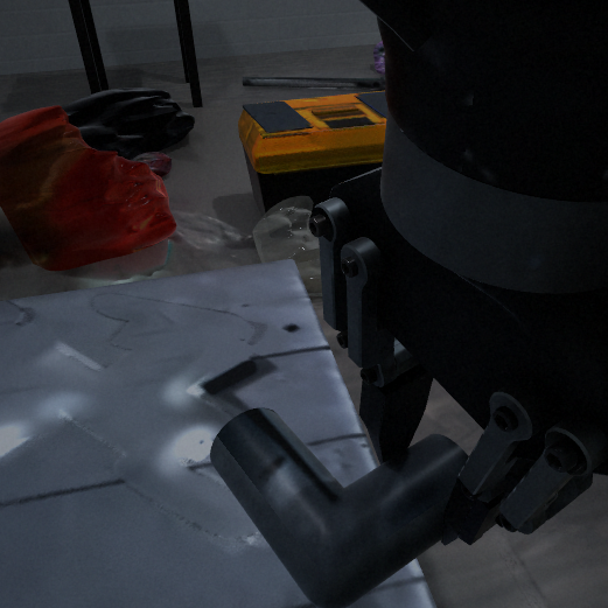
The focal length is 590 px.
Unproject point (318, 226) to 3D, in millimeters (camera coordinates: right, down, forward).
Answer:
(4, -18, 145)

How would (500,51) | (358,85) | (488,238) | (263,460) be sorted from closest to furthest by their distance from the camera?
(500,51), (488,238), (263,460), (358,85)

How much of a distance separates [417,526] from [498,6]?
0.163 meters

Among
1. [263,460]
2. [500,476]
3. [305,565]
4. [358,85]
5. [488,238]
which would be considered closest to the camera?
[488,238]

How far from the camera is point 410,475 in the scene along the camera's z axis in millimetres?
197

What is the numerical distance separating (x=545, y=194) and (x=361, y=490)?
5.43 inches

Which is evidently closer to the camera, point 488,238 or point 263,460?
point 488,238

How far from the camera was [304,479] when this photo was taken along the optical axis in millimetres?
200

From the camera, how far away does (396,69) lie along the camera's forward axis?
0.089m

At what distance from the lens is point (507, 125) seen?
0.254 ft

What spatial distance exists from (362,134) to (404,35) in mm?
1033

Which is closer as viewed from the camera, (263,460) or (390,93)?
(390,93)

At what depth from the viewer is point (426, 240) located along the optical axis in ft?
0.332

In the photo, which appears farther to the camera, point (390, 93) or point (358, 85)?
point (358, 85)

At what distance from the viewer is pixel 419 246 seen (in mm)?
103

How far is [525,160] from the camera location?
0.261 feet

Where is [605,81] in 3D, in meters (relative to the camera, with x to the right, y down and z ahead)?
(0.034, -0.025, 0.067)

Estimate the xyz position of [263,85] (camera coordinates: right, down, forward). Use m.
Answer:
(-0.131, -0.714, 1.992)

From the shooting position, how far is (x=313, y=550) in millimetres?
181

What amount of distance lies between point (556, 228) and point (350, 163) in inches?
40.18

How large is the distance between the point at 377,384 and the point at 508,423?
0.068 m

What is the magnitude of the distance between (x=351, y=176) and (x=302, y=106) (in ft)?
0.595

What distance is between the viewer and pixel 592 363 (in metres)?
0.101
